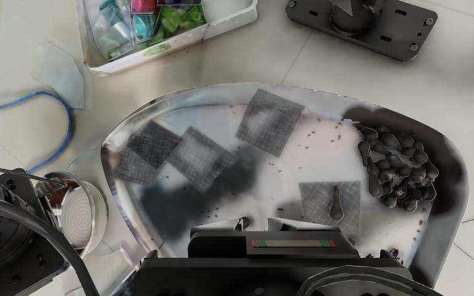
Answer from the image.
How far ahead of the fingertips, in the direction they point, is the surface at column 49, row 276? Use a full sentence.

The remaining forward travel before the fingers are even with the surface at column 49, row 276 is 0.7 centimetres.

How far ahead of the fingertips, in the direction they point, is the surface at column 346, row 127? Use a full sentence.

The remaining forward travel before the fingers are even with the surface at column 346, row 127 is 6.5 centimetres.

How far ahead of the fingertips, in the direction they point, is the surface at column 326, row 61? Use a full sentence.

The remaining forward travel before the fingers are even with the surface at column 326, row 61 is 25.2 centimetres.

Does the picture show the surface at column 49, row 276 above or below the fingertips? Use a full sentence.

In the picture, the surface at column 49, row 276 is below the fingertips.

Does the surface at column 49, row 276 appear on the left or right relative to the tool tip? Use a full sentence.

In the photo, the surface at column 49, row 276 is found to the left of the gripper.

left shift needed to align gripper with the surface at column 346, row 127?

Nope

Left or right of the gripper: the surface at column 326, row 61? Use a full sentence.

The surface at column 326, row 61 lies to the gripper's right.

